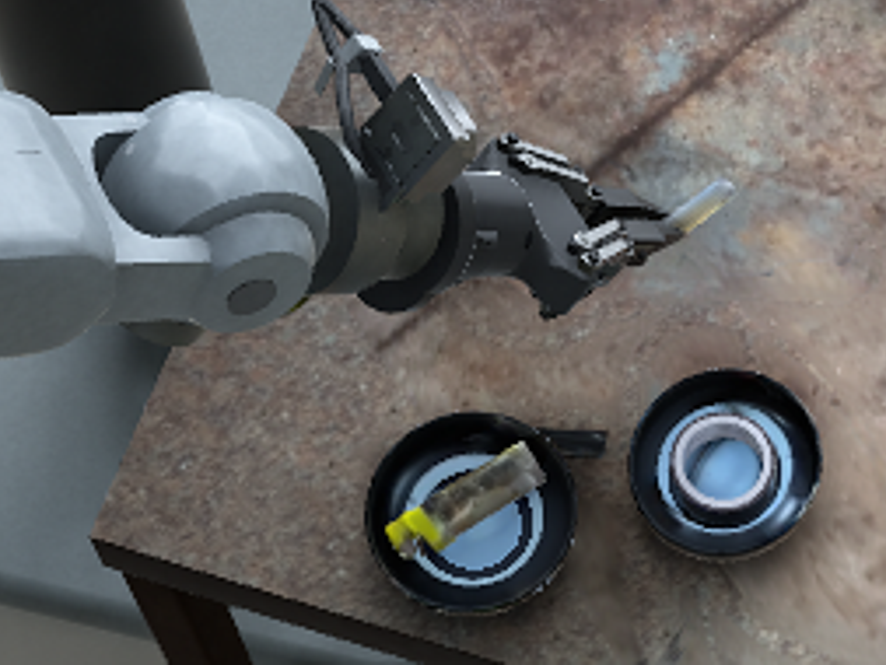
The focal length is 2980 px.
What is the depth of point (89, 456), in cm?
215.7
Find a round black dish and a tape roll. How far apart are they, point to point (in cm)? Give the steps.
Round black dish: at (789, 439), depth ≈ 150.9 cm
Tape roll: at (758, 432), depth ≈ 150.3 cm
Difference across the image ≈ 1.7 cm
Depth difference = 150.9 - 150.3 = 0.6 cm
Distance = sqrt(difference across the image^2 + depth difference^2) = sqrt(1.7^2 + 0.6^2) = 1.8 cm
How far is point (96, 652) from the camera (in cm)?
215.9
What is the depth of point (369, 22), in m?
1.657
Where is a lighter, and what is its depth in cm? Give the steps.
Pixel: (464, 502)
Edges: (398, 549), (533, 458)
Apparent span = sqrt((533 - 398)^2 + (549 - 458)^2) = 163 px
True span ≈ 8.1 cm
Distance from the camera = focal length * true span / apparent span = 2980 * 8.1 / 163 = 148.1 cm
